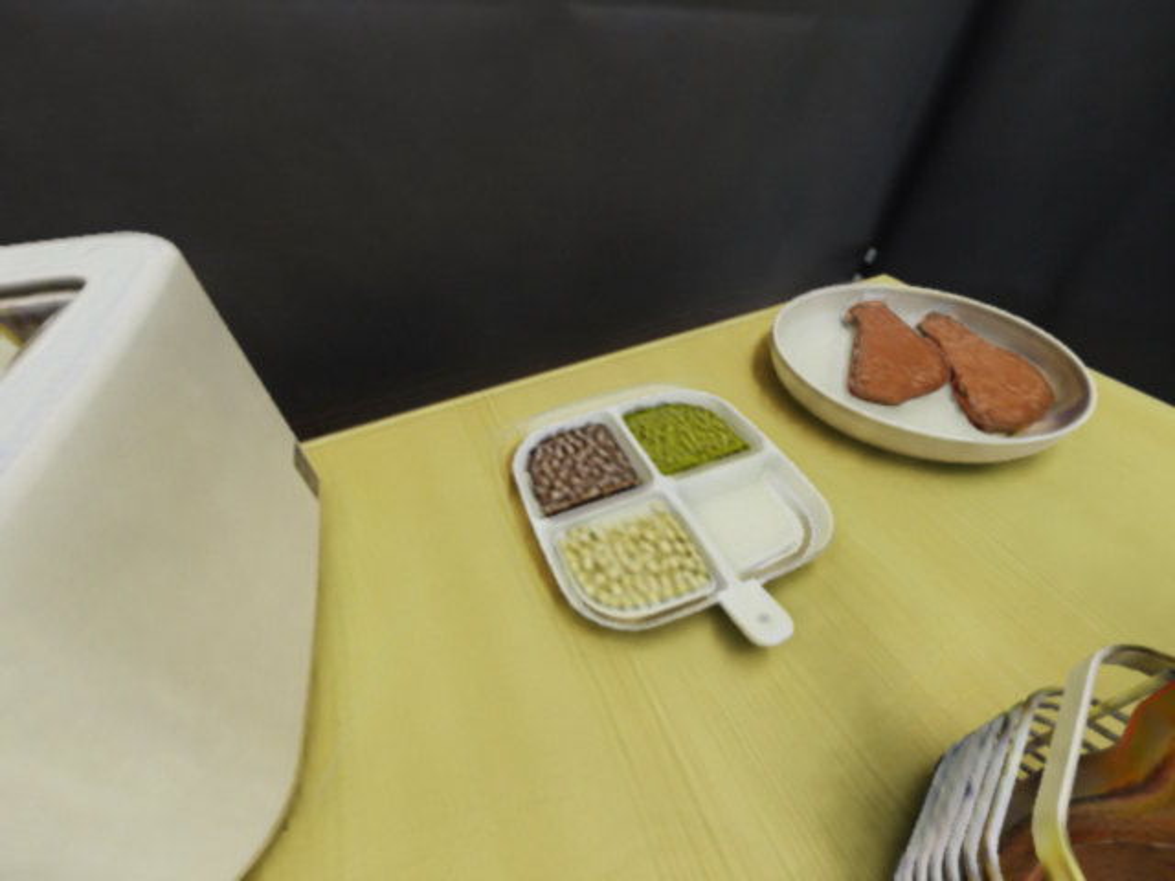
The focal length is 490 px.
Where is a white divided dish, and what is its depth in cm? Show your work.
Location: (740, 512)
Opposite edges: (521, 493), (833, 531)
Apparent size = √((833 - 521)² + (531 - 493)²) = 314 px
Physical size ≈ 17.6 cm
Depth = focal length × physical size / apparent size = 490 × 17.6 / 314 = 27.5 cm
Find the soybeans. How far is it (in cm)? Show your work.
Location: (604, 557)
Opposite edges: (572, 585), (690, 541)
Apparent size = √((690 - 572)² + (585 - 541)²) = 126 px
Physical size ≈ 6.6 cm
Depth = focal length × physical size / apparent size = 490 × 6.6 / 126 = 25.7 cm
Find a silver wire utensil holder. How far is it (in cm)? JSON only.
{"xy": [957, 828], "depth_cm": 13.9}
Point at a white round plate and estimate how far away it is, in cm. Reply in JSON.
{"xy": [810, 316], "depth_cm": 42.6}
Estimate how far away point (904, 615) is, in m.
0.241
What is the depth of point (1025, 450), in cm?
28.7
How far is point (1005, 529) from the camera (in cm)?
27.6
